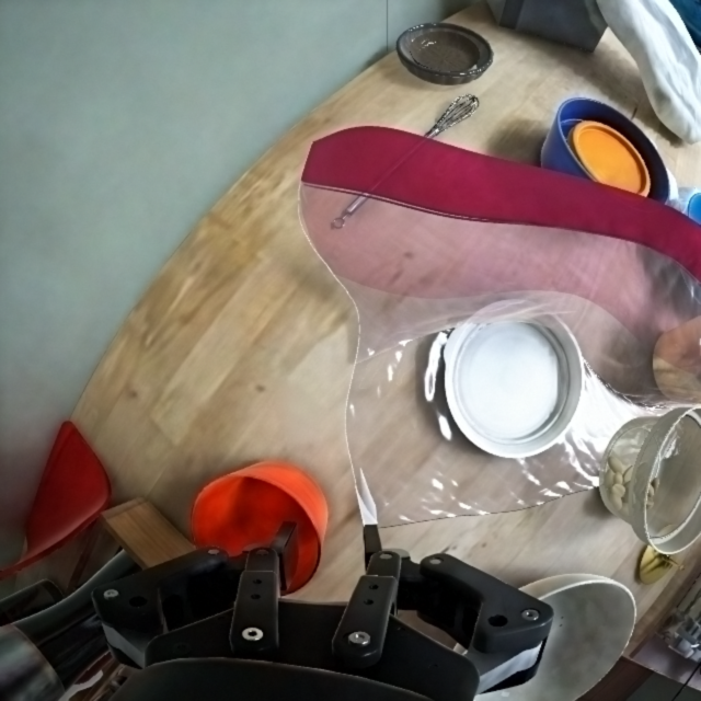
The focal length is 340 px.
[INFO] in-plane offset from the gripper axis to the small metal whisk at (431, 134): right by 7.2 centimeters / up by 27.0 centimeters
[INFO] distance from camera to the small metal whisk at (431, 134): 22.2 centimeters
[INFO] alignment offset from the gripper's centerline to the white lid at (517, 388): right by 11.6 centimeters / up by 7.8 centimeters
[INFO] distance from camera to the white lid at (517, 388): 19.7 centimeters
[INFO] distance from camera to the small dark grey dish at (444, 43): 23.1 centimeters
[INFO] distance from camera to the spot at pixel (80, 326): 19.7 centimeters
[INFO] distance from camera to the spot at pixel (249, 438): 21.3 centimeters
